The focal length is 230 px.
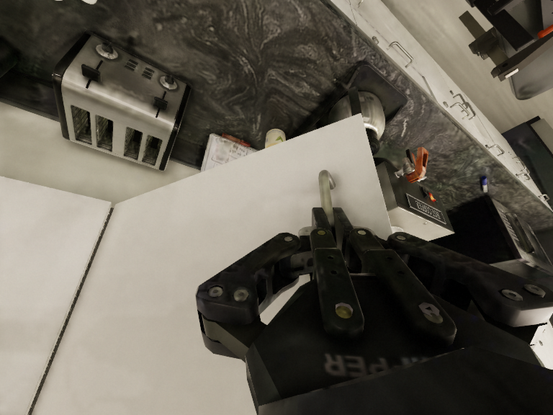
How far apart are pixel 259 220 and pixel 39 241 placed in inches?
12.48

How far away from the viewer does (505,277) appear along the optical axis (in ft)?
0.287

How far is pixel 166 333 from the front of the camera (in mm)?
215

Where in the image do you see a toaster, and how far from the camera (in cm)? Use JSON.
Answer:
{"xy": [105, 91], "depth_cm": 51.9}

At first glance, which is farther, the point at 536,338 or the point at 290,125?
the point at 290,125

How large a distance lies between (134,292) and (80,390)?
0.101 metres

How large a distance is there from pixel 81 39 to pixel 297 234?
0.712 m

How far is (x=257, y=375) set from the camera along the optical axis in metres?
0.061

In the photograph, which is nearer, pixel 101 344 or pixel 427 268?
pixel 427 268

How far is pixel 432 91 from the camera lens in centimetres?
82.1

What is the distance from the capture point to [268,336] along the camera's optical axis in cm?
7.0

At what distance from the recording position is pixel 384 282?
8.4 centimetres

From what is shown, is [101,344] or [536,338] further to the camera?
[101,344]

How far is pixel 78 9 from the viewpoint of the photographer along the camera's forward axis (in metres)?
0.521

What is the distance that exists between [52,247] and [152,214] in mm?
142

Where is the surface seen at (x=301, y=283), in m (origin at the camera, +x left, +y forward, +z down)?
(-0.019, 0.177, 0.059)

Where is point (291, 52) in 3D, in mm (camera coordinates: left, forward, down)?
(-39, 600, -407)

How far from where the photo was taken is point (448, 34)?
132.8 cm
